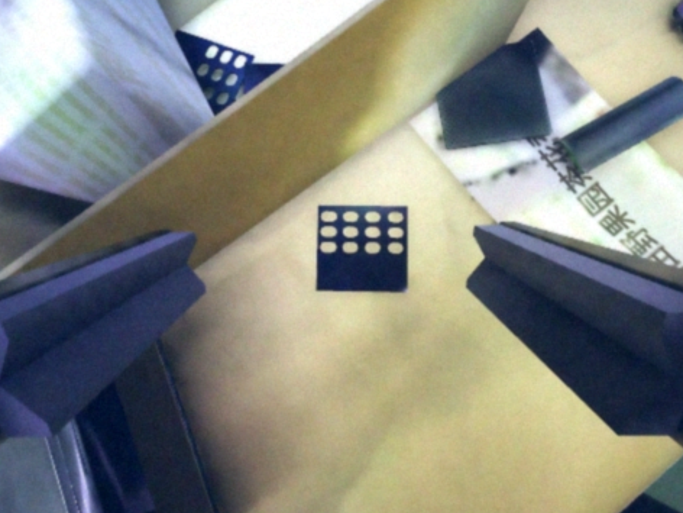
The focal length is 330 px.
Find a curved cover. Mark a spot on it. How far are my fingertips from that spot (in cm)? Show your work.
Where the fingertips would meet: pixel (334, 246), depth ≈ 11.6 cm
Curved cover: pixel (640, 122), depth ≈ 16.4 cm
Ahead = object depth - fingertip depth = 16.4 - 11.6 = 4.8 cm
Right of the fingertips ≈ 15.4 cm
Down from the fingertips ≈ -7.0 cm
Straight-line distance = √(ahead² + right² + down²) = √(4.8² + 15.4² + (-7.0)²) = 17.6 cm
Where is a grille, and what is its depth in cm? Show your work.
Location: (508, 115)
Opposite edges: (438, 106), (542, 86)
Apparent span = √((542 - 438)² + (106 - 86)²) = 106 px
Real span ≈ 5.5 cm
Distance = focal length · real span / apparent span = 330 · 5.5 / 106 = 17.1 cm
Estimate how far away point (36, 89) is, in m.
0.089
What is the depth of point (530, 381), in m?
0.162
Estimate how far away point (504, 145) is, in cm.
17.2
